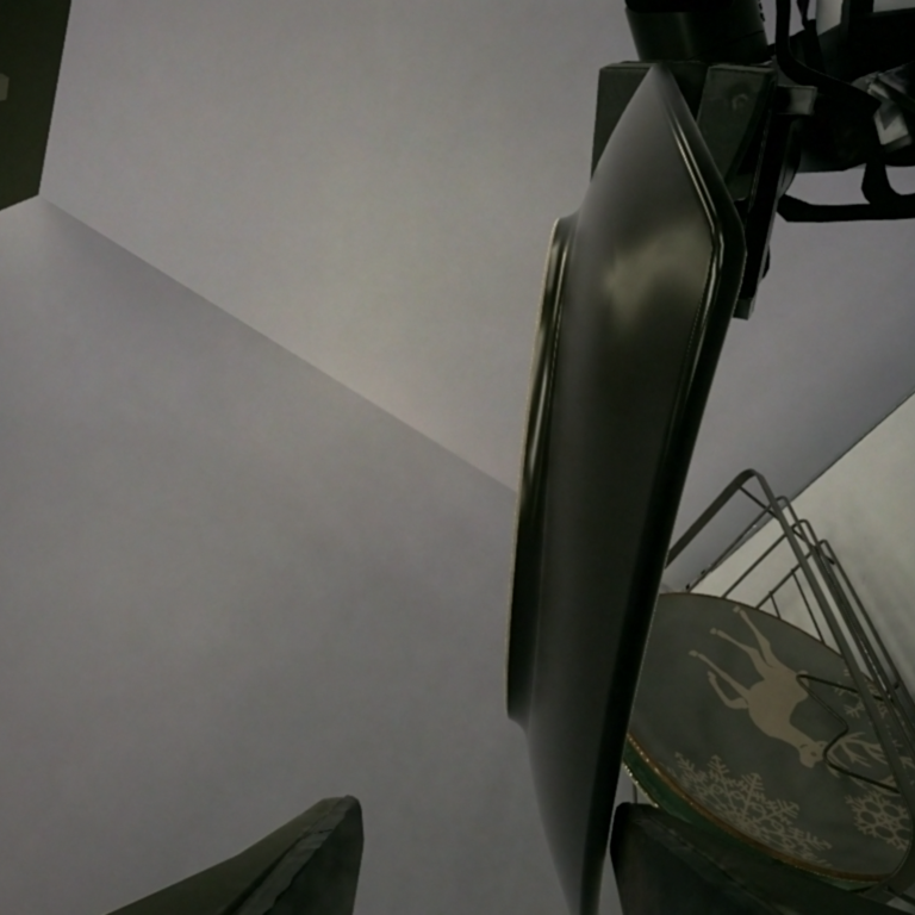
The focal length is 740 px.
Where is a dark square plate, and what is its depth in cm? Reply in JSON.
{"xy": [597, 456], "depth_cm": 10.6}
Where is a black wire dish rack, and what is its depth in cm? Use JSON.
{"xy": [900, 882], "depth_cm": 32.0}
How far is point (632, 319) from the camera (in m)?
0.102
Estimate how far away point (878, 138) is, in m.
0.328
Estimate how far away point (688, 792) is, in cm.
38.7
